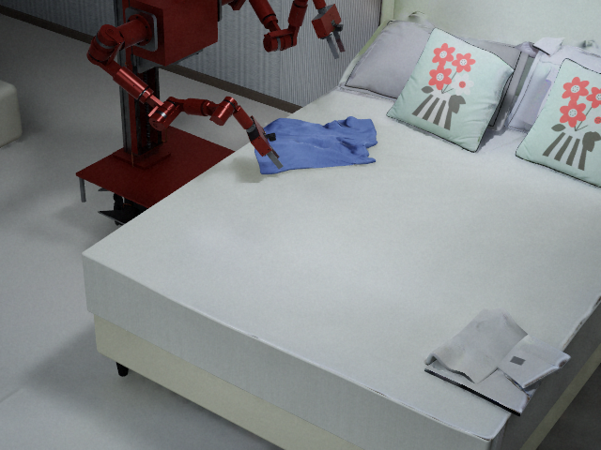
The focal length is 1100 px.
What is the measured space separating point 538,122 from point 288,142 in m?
0.951

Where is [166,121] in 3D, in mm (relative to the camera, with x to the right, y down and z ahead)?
(-477, -370, 3932)

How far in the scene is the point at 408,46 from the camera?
4.600m

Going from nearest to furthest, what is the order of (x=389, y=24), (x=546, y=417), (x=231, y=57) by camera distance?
(x=546, y=417), (x=389, y=24), (x=231, y=57)

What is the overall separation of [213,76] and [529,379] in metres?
3.247

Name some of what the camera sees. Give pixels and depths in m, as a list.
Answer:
- folded cloth [492,339]: 3.173 m
- green cushion [457,111]: 4.260 m

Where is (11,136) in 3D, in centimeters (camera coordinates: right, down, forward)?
(-137.6, -42.3, 525.2)

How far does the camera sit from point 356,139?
4.260 metres

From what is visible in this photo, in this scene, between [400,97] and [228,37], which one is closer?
[400,97]

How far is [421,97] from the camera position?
14.280 ft

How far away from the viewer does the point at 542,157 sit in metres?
4.130

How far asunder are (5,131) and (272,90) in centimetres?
135.5

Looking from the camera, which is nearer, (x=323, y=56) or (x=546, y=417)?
(x=546, y=417)

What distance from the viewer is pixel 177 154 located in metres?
4.690

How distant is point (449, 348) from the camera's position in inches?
123.31

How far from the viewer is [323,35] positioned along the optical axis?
4183 mm

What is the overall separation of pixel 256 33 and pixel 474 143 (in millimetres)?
1718

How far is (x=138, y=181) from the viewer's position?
4491 mm
